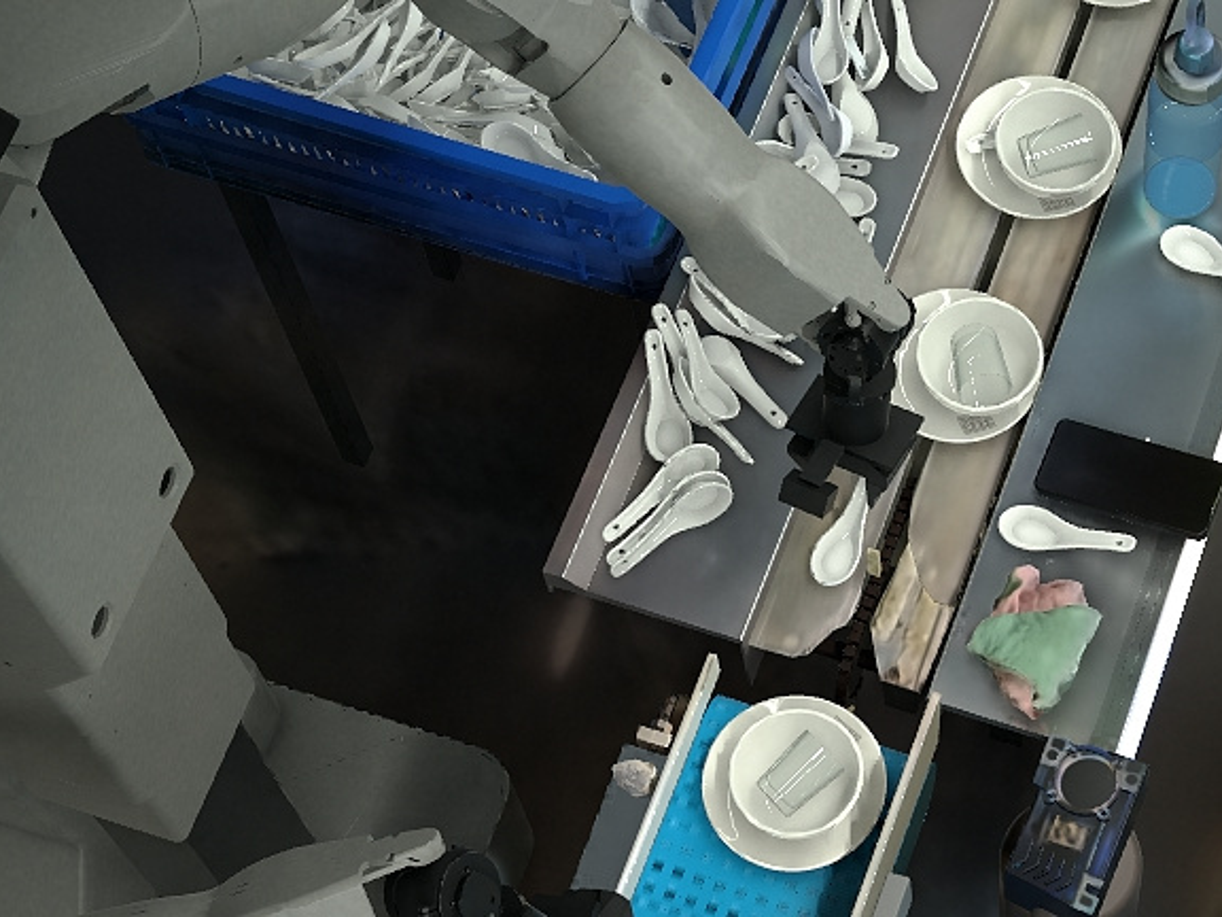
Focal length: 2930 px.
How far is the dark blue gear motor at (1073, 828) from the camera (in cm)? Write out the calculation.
Actual span ~ 10.8 cm
Edge pixels: (1010, 824), (1134, 833)
Span in pixels = sqrt((1134 - 1010)**2 + (833 - 824)**2) = 124 px
Distance from the camera = focal length * actual span / span in pixels = 2930 * 10.8 / 124 = 255.2 cm
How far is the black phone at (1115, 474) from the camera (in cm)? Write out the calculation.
Actual span ~ 16.4 cm
Edge pixels: (1044, 454), (1219, 504)
Span in pixels = sqrt((1219 - 1044)**2 + (504 - 454)**2) = 182 px
Distance from the camera = focal length * actual span / span in pixels = 2930 * 16.4 / 182 = 264.0 cm
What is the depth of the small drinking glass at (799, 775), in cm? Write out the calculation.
Actual span ~ 6.2 cm
Edge pixels: (773, 802), (826, 749)
Span in pixels = sqrt((826 - 773)**2 + (802 - 749)**2) = 75 px
Distance from the camera = focal length * actual span / span in pixels = 2930 * 6.2 / 75 = 242.2 cm
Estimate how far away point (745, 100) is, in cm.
281.7
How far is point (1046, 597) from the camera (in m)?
2.568
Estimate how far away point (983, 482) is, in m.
2.672
